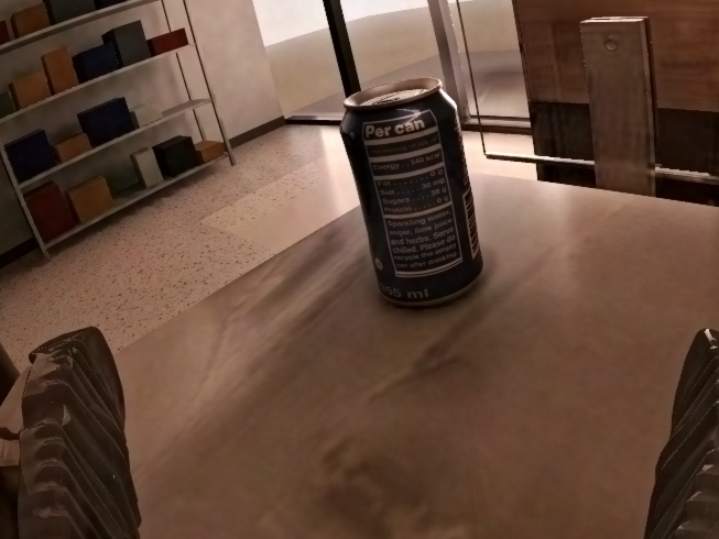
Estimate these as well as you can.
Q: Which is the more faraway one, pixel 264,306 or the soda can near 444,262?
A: pixel 264,306
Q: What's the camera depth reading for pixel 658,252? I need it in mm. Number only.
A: 289
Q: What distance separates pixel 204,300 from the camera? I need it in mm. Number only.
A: 382
